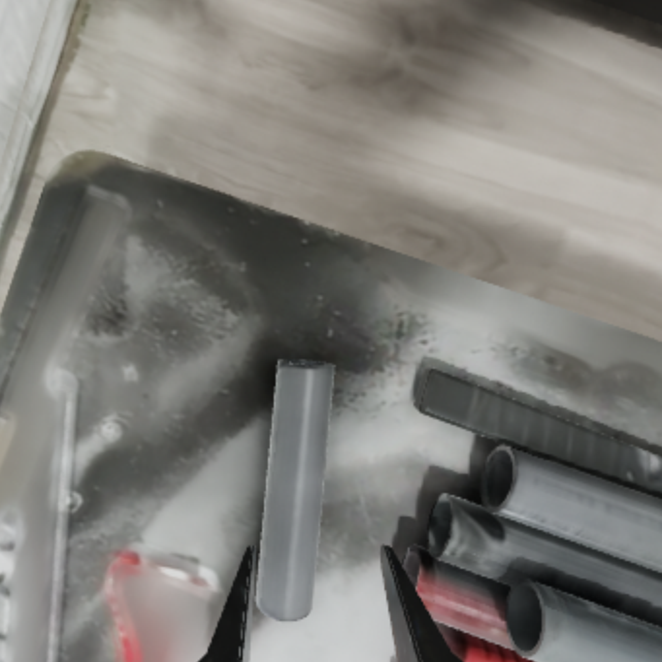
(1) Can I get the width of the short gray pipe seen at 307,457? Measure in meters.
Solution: 0.021
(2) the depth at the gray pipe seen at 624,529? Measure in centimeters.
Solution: 13.8
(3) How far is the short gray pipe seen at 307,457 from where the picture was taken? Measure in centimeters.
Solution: 14.8
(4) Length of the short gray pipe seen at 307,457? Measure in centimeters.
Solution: 9.2
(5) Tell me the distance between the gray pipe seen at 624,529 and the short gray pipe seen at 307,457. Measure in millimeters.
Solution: 107
